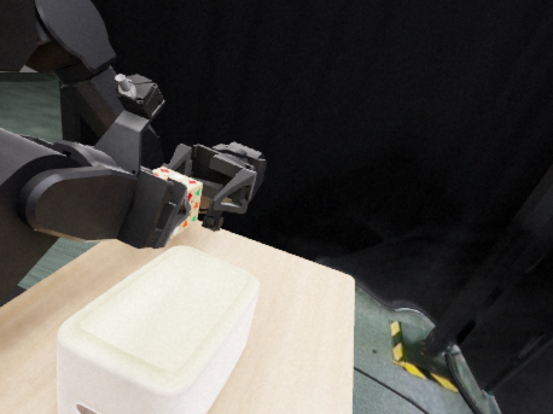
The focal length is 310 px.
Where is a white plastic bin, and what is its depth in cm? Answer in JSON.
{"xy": [198, 321], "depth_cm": 41.2}
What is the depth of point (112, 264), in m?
0.65
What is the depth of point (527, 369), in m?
1.37
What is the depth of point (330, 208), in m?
1.85
